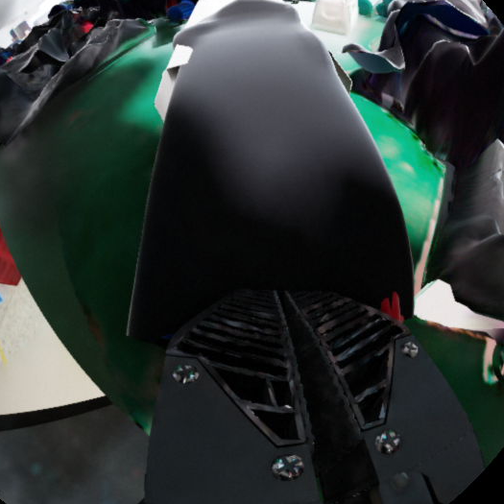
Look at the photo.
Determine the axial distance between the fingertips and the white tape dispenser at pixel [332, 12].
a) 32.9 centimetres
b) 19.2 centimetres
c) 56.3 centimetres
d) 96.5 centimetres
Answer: b)
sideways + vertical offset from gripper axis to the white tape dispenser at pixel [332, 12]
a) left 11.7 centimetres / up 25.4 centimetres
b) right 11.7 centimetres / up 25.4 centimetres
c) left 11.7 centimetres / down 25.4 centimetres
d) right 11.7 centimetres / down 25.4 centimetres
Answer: b)
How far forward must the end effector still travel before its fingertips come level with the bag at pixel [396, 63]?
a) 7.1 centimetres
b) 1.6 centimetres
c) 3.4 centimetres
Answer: a)
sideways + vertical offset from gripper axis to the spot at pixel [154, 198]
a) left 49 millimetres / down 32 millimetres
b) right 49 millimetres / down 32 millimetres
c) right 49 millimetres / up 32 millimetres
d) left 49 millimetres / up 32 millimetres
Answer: d)
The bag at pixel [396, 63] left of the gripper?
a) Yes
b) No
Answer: b)
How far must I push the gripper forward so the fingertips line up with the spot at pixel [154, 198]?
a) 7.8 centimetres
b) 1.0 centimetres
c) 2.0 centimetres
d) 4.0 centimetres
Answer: c)
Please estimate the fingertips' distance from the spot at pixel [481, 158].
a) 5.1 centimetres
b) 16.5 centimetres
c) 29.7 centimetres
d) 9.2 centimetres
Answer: b)
